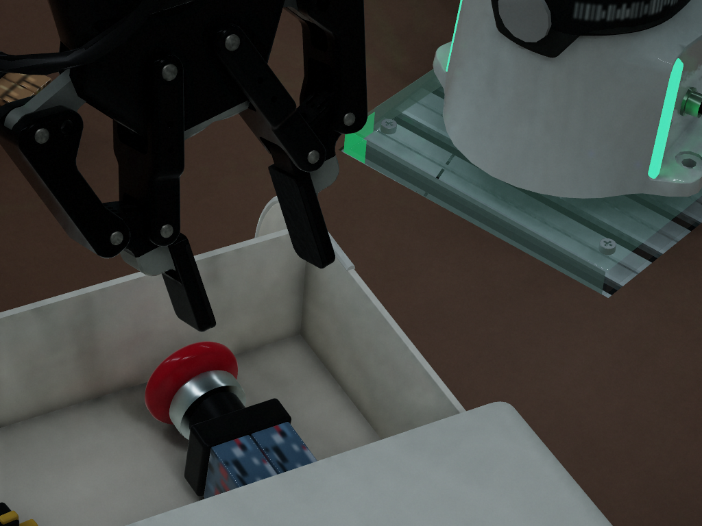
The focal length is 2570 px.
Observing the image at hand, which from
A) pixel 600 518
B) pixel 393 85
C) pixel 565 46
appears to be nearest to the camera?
pixel 600 518

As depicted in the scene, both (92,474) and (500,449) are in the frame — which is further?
(92,474)

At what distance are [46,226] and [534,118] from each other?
282 mm

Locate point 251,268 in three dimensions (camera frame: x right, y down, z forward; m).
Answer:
(-0.040, 0.002, 1.033)

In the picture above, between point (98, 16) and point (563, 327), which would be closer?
point (98, 16)

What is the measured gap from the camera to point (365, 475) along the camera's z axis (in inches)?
35.76

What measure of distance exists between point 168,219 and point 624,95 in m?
0.59

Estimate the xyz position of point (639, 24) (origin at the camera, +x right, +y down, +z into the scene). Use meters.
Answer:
(0.158, -0.131, 1.405)

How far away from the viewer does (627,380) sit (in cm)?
138.9

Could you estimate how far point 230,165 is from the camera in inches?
59.45

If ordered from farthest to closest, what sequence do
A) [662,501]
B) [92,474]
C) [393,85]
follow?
[393,85] > [662,501] > [92,474]

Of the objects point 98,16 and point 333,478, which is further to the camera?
point 333,478

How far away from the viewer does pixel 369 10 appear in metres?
1.64

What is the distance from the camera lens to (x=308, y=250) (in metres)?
0.94

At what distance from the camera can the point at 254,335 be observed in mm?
1059

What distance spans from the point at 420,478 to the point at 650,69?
22.23 inches

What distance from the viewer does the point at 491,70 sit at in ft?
4.77

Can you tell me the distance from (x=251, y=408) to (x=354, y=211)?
50.7cm

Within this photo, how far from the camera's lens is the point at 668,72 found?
142.6 cm

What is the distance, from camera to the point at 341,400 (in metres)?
1.04

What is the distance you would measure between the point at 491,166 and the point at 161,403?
1.650 feet

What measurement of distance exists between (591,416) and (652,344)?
2.81 inches

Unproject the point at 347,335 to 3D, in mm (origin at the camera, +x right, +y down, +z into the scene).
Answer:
(-1, 29, 1029)
